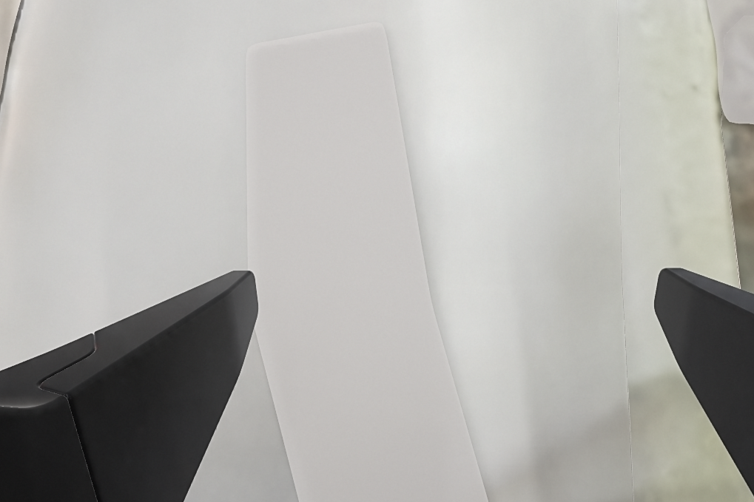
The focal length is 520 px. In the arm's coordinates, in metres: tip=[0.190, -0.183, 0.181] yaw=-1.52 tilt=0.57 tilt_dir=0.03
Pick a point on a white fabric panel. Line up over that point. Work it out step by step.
White fabric panel: pixel (314, 268)
Going straight down, the gripper lands at: (437, 308)
Error right in the image ~ -0.050 m
Error up in the image ~ 0.017 m
Image right, in the arm's axes = (cos(yaw), sin(yaw)) = (cos(-1.52), sin(-1.52)) = (0.051, -0.999)
Image up, in the arm's axes = (-sin(yaw), cos(yaw)) = (0.999, 0.051)
Move = error right * image right + error up * image up = -0.050 * (0.051, -0.999) + 0.017 * (0.999, 0.051) = (0.014, 0.051) m
Target = tip + move = (0.190, -0.183) + (0.014, 0.051) = (0.204, -0.132) m
Distance to move = sqrt(0.014**2 + 0.051**2) = 0.053 m
Lined up before the move (within 0.02 m)? 0.053 >= 0.02, so no
